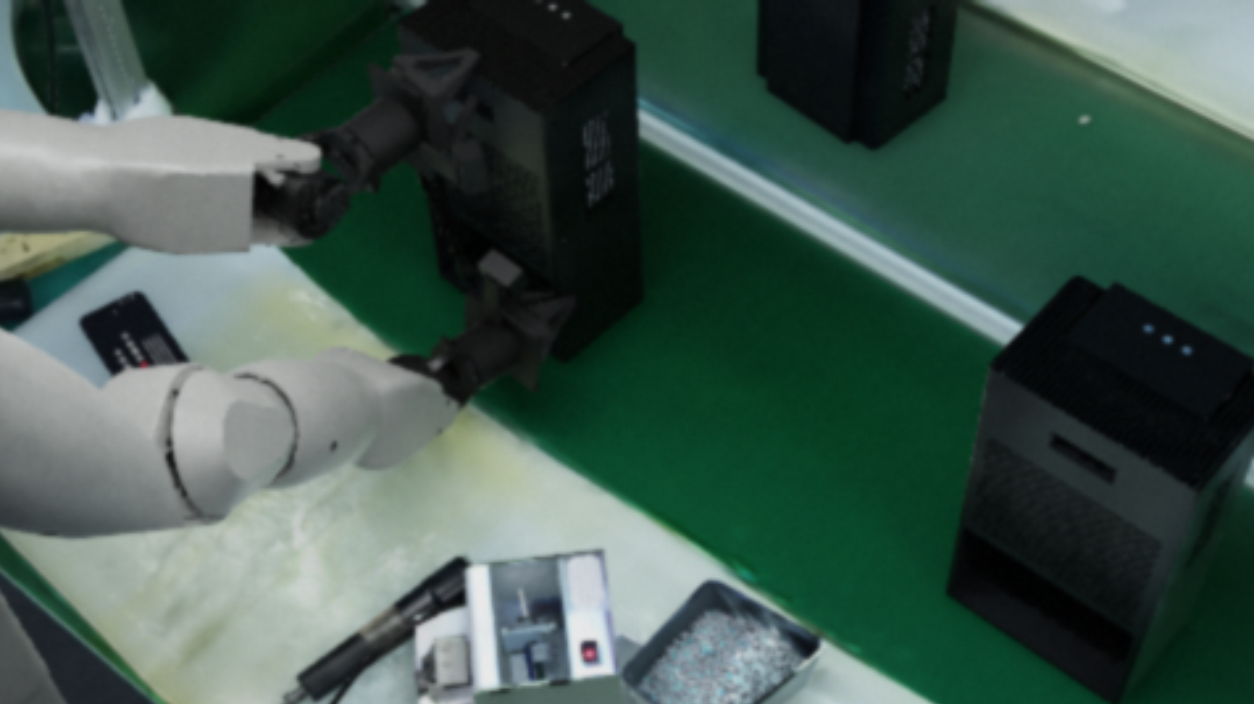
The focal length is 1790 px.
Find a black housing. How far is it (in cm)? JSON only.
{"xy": [1105, 395], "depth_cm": 142.8}
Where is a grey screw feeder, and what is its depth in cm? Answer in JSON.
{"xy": [492, 631], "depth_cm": 152.1}
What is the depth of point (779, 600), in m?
1.74
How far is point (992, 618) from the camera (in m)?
1.71
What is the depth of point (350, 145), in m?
1.59
